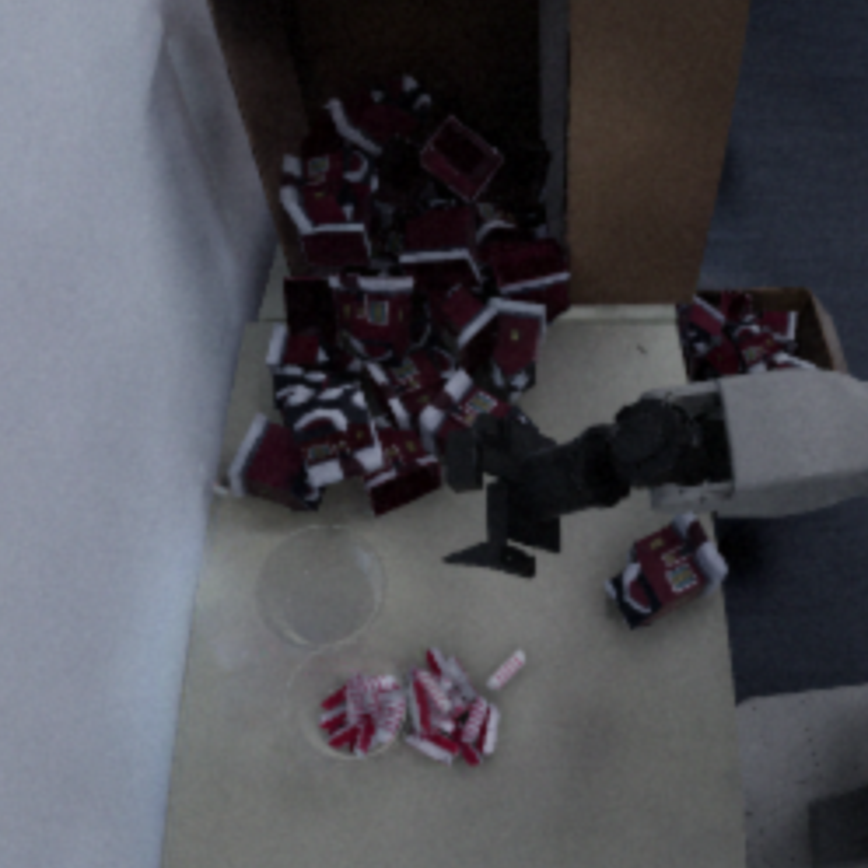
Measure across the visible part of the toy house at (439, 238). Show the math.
True size ≈ 11.7 cm
Edges: (439, 199), (439, 289)
Size in pixels = 289 − 199 = 90 px
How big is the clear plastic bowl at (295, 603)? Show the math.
True size ≈ 14.5 cm
Edges: (256, 588), (388, 588)
Size in pixels = 388 − 256 = 132 px
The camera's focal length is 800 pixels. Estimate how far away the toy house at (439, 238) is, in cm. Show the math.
Distance from the camera = focal length × true size / size in pixels = 800 × 11.7 / 90 = 104.0 cm
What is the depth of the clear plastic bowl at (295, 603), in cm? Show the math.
Distance from the camera = focal length × true size / size in pixels = 800 × 14.5 / 132 = 87.9 cm
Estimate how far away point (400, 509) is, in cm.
93.9
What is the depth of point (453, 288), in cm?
101.0
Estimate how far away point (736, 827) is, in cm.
66.4
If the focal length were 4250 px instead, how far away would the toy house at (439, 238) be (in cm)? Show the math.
Distance from the camera = focal length × true size / size in pixels = 4250 × 11.7 / 90 = 552.5 cm
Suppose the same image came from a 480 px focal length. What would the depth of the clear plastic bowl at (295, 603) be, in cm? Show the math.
Distance from the camera = focal length × true size / size in pixels = 480 × 14.5 / 132 = 52.7 cm
